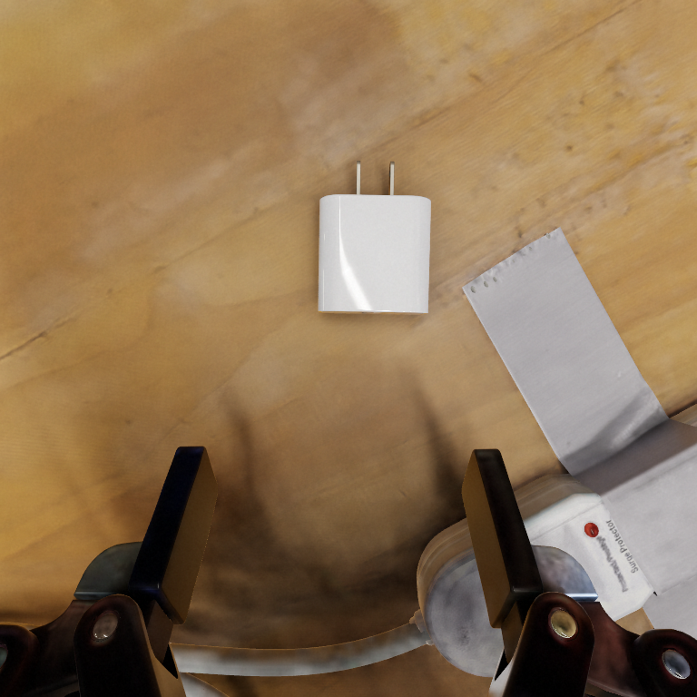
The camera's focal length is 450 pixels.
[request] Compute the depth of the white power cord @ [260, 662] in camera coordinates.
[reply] 6.9 in.
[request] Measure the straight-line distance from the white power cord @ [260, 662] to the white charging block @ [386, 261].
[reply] It comes to 6.3 in.
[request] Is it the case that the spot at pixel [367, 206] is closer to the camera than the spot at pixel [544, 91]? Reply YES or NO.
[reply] YES
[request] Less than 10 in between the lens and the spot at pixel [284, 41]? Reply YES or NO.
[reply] YES
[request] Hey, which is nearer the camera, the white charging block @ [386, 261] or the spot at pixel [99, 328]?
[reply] Should be the white charging block @ [386, 261].
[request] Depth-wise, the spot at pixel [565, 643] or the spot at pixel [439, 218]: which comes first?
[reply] The spot at pixel [565, 643] is nearer the lens.
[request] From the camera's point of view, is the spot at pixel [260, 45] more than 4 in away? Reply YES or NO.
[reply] YES
